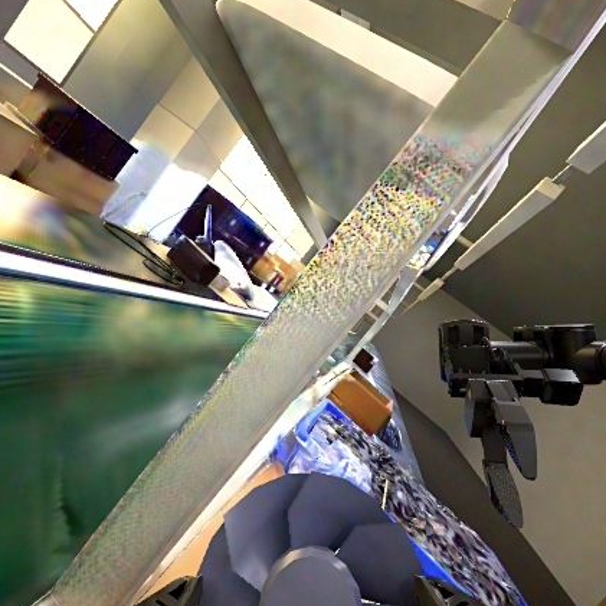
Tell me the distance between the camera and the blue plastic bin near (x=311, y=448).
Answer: About 18.8 inches.
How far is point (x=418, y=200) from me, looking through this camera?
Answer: About 7.0 inches.
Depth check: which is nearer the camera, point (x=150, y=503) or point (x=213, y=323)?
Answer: Point (x=150, y=503).
